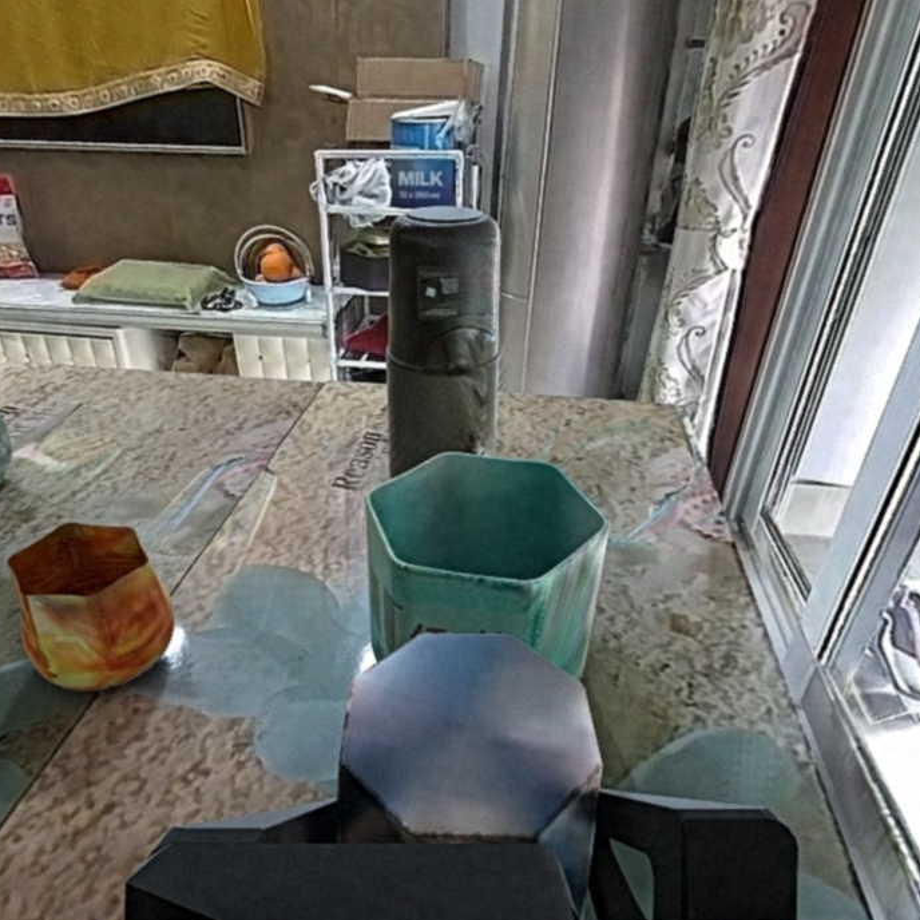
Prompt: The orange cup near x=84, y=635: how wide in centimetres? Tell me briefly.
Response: About 6.6 centimeters, judging by the image.

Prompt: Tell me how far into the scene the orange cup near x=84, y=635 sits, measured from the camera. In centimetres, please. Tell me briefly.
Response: That's 30.7 centimeters.

